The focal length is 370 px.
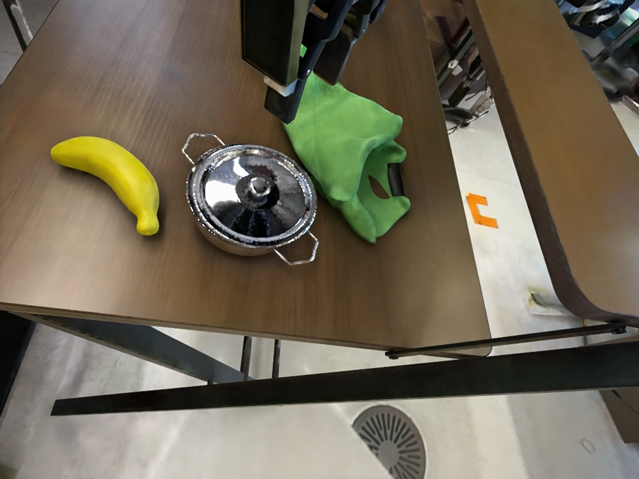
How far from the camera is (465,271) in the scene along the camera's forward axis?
37.5 cm

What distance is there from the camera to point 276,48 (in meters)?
0.177

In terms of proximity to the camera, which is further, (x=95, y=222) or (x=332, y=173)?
(x=332, y=173)

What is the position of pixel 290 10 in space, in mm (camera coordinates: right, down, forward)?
(-12, -97, 155)

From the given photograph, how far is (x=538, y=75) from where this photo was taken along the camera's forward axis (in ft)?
1.142

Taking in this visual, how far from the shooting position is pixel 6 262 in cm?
24.1

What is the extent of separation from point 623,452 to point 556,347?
0.363 meters

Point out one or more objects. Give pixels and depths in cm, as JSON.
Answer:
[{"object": "toy banana", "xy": [89, 158], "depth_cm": 26.7}, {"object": "silver pot lid", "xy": [269, 183], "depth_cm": 30.0}, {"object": "green cloth", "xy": [332, 151], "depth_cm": 35.1}]

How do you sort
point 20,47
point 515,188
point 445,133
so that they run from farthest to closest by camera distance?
1. point 515,188
2. point 20,47
3. point 445,133

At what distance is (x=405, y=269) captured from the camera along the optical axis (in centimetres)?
35.0

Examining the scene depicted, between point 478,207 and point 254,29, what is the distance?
151.5cm

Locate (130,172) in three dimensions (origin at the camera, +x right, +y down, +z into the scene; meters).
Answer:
(-0.138, -0.049, 0.268)

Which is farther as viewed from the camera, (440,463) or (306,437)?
(440,463)

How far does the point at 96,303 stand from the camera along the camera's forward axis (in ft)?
0.814

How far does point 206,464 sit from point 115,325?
0.633 metres

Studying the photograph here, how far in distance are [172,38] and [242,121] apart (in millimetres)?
125

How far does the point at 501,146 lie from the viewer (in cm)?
178.8

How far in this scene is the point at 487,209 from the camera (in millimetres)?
1535
